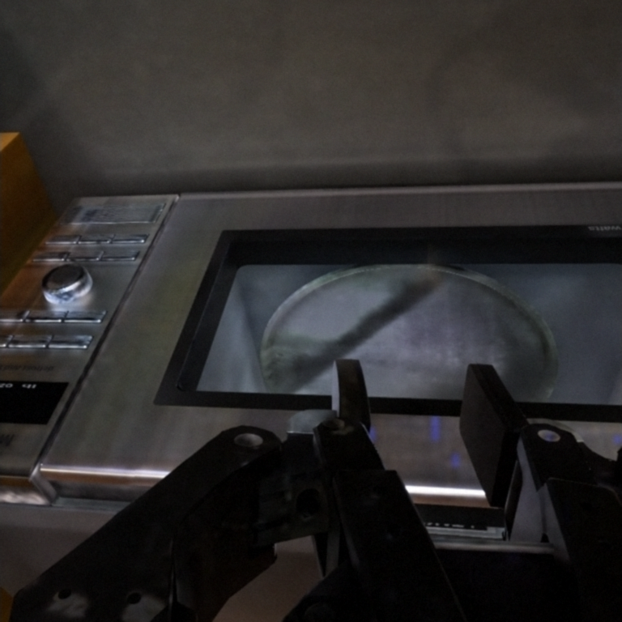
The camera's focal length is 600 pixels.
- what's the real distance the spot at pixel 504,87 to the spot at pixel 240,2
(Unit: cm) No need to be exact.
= 19
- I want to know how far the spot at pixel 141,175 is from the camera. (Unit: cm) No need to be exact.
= 50
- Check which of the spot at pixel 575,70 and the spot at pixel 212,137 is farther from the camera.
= spot at pixel 212,137
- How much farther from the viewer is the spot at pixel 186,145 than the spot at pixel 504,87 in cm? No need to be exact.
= 6
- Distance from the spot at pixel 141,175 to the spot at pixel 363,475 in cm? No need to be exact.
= 45
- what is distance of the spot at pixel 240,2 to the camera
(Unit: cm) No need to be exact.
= 40
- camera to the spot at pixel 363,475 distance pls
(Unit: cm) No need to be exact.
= 10
